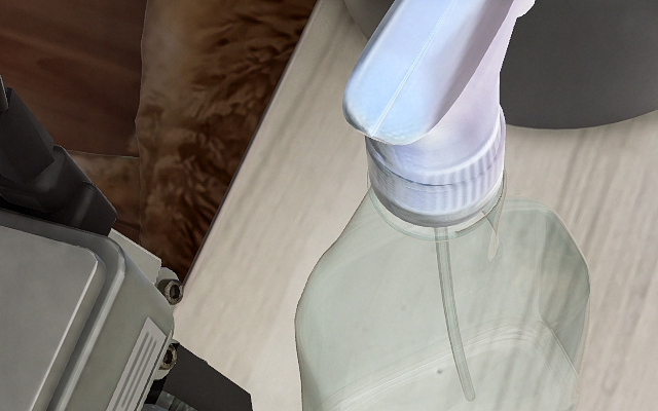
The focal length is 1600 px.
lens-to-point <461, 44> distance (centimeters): 34.3
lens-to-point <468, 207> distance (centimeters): 38.6
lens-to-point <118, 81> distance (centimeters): 124.4
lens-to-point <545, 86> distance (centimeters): 60.0
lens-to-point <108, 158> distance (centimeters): 118.3
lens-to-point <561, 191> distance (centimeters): 62.0
